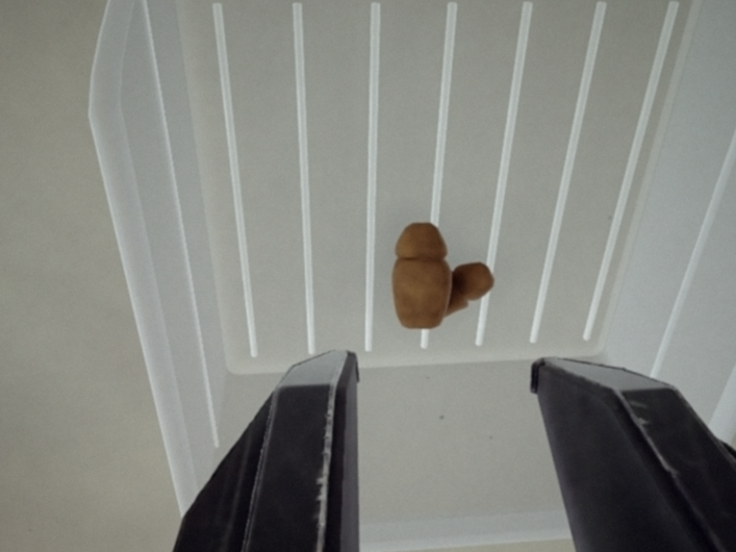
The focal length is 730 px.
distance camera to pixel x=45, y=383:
17 centimetres.
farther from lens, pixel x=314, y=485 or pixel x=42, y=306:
Pixel x=42, y=306.
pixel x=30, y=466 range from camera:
18 centimetres.
